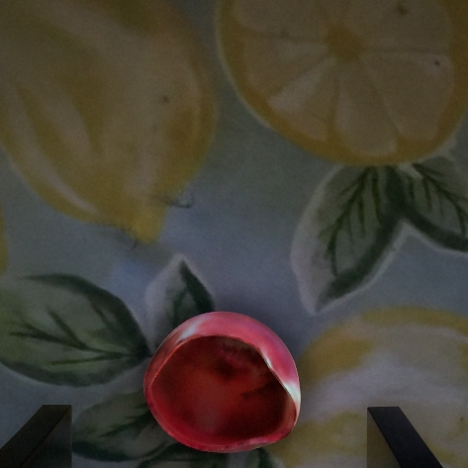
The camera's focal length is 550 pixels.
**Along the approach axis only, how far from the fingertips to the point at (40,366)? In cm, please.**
around 3.3 cm

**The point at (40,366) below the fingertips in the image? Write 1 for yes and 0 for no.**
0

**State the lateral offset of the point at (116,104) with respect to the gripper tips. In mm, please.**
left 31 mm

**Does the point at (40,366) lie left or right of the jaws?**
left

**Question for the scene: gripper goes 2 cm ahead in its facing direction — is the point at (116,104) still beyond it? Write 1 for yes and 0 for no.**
1

